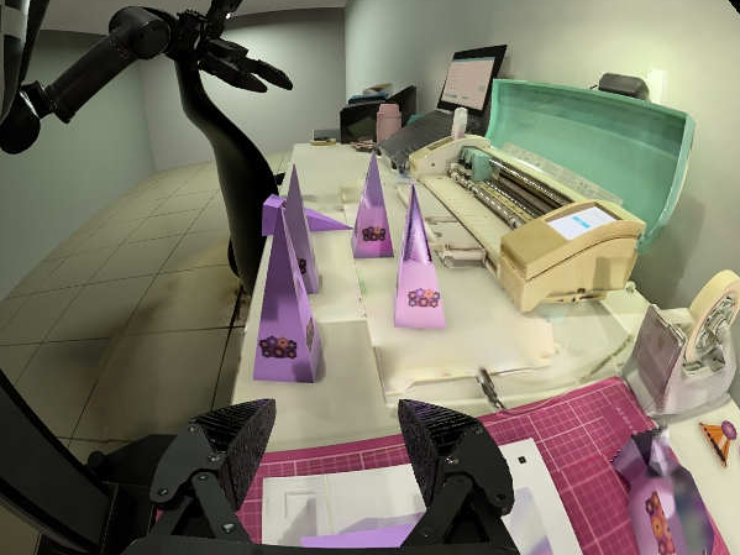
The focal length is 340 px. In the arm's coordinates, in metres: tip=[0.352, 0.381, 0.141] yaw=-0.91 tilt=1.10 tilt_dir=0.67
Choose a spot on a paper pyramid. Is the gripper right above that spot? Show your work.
Paper pyramid: at (420, 281)
Going straight down, the gripper lands at: (341, 468)
Offset right in the image ≈ 0.079 m
Offset up in the image ≈ 0.168 m
Image right, in the arm's axes = (cos(yaw), sin(yaw)) = (cos(-0.91), sin(-0.91)) = (0.614, -0.790)
Image up, in the arm's axes = (-sin(yaw), cos(yaw)) = (0.790, 0.614)
Move = offset right * image right + offset up * image up = 0.079 * (0.614, -0.790) + 0.168 * (0.790, 0.614) = (0.181, 0.041) m
Goal = tip + move = (0.352, 0.381) + (0.181, 0.041) = (0.533, 0.422) m
Distance to move = sqrt(0.181^2 + 0.041^2) = 0.186 m
Lined up (within 0.02 m)? 0.186 >= 0.02, so no
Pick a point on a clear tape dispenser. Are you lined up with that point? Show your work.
Clear tape dispenser: at (656, 365)
Going straight down, the gripper lands at: (341, 468)
Offset right in the image ≈ 0.299 m
Offset up in the image ≈ 0.034 m
Image right, in the arm's axes = (cos(yaw), sin(yaw)) = (cos(-0.91), sin(-0.91)) = (0.614, -0.790)
Image up, in the arm's axes = (-sin(yaw), cos(yaw)) = (0.790, 0.614)
Move = offset right * image right + offset up * image up = 0.299 * (0.614, -0.790) + 0.034 * (0.790, 0.614) = (0.210, -0.215) m
Goal = tip + move = (0.352, 0.381) + (0.210, -0.215) = (0.562, 0.166) m
Distance to move = sqrt(0.210^2 + (-0.215)^2) = 0.301 m
Lined up (within 0.02 m)? 0.301 >= 0.02, so no
